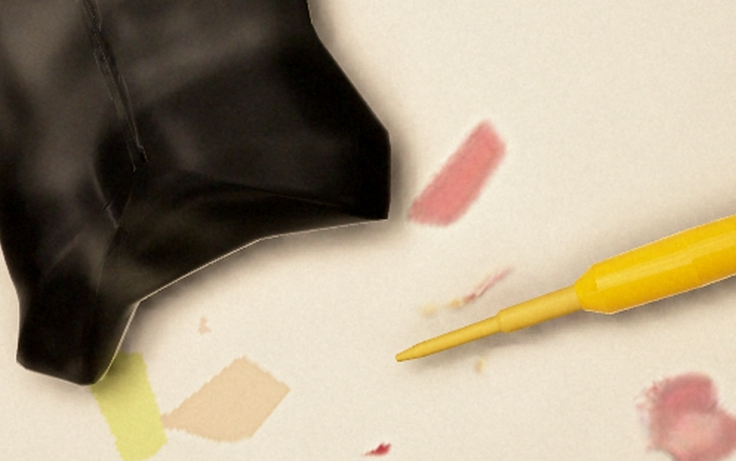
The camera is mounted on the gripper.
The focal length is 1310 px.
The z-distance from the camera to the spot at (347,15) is 11.9 in.
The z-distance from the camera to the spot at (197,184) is 11.1 in.
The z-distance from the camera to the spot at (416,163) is 11.6 in.
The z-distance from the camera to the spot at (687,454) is 10.7 in.
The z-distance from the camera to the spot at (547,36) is 11.4 in.
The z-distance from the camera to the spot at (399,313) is 11.5 in.
